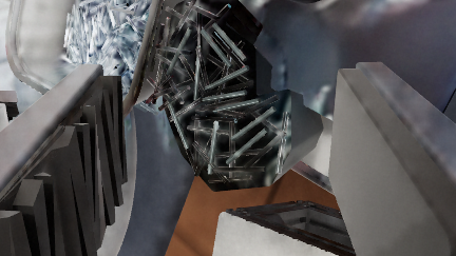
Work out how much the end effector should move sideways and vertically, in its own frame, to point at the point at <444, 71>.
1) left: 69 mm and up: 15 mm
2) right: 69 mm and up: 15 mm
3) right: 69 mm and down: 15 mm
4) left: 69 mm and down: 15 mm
3
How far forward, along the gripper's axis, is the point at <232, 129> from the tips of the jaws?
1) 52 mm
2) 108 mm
2
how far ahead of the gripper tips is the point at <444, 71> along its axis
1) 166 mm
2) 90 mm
2
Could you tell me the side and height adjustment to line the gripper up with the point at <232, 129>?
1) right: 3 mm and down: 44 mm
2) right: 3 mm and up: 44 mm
1
